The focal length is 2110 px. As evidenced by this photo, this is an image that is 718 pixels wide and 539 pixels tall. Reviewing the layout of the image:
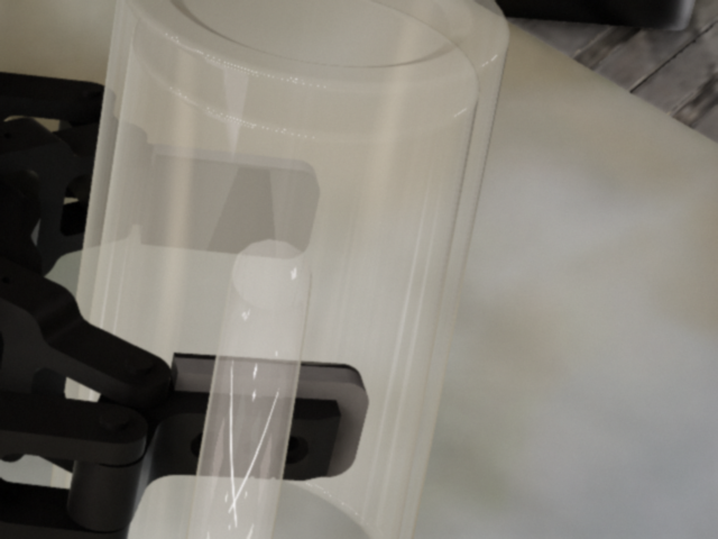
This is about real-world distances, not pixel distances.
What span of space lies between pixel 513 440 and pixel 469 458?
0.59 inches

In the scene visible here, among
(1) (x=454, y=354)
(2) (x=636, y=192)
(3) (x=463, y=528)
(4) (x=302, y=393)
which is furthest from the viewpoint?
(2) (x=636, y=192)

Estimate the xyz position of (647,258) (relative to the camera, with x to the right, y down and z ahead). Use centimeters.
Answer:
(9.0, -0.3, 65.7)

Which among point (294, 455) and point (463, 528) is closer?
point (294, 455)

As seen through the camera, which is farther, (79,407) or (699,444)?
(699,444)

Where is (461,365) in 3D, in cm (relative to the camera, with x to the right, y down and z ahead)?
(3.0, 2.8, 62.0)

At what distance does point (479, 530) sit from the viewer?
580mm

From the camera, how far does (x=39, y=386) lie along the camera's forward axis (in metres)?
0.393

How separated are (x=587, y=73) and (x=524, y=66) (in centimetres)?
2.1

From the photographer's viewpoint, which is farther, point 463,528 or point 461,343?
point 461,343

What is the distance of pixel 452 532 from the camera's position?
57.9 cm

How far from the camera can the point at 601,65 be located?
2.358 feet

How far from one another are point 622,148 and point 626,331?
8.0cm

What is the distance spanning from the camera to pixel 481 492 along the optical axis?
589 mm

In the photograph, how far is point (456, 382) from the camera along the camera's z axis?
615 millimetres

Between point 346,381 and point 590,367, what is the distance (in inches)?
9.39

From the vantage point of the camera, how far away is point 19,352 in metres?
0.389

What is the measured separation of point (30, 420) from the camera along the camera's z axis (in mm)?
364

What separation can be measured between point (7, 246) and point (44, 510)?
0.063m

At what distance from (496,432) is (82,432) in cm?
25.7

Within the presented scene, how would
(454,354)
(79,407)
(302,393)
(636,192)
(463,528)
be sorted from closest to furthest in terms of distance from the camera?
(79,407) → (302,393) → (463,528) → (454,354) → (636,192)

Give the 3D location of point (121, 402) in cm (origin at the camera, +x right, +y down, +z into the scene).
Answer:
(-4.3, 2.4, 38.1)

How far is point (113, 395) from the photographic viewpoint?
0.382 m
